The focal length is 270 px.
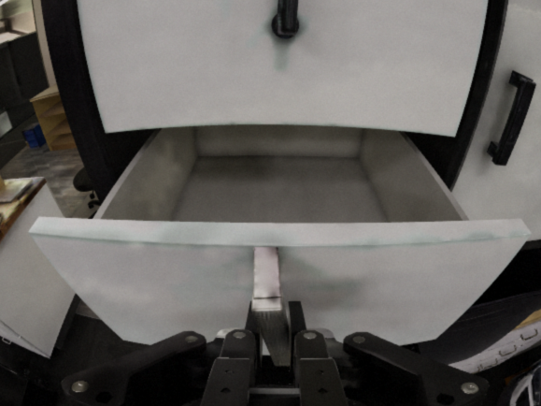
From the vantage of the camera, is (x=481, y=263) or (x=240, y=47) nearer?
(x=481, y=263)

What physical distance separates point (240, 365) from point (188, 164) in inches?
15.10

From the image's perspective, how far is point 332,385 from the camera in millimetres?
62

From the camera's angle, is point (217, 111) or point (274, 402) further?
point (217, 111)

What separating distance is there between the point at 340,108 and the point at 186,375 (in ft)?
0.671

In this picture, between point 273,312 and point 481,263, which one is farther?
point 481,263

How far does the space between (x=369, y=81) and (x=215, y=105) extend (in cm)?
12.3

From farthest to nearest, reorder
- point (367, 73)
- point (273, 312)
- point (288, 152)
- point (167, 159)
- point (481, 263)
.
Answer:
point (288, 152)
point (167, 159)
point (367, 73)
point (481, 263)
point (273, 312)

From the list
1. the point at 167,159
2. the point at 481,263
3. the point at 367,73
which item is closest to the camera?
the point at 481,263

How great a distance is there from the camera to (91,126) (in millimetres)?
209

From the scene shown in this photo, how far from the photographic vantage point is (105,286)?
0.159 metres

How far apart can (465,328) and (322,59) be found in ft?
1.404

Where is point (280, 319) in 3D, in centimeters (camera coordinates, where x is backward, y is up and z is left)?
(-10.7, -4.8, -0.4)

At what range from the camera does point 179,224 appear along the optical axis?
0.443ft

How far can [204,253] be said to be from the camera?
0.129 m

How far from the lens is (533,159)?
21.8 cm

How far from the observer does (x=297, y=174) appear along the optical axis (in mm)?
426

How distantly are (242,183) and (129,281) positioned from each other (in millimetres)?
272

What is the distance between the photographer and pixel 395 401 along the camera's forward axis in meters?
0.073

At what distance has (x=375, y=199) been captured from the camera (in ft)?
1.243

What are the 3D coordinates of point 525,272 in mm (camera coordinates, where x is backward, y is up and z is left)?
(-373, -142, -516)

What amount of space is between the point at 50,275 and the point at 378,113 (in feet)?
6.039

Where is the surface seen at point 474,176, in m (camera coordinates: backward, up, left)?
(-0.239, 0.029, -0.220)
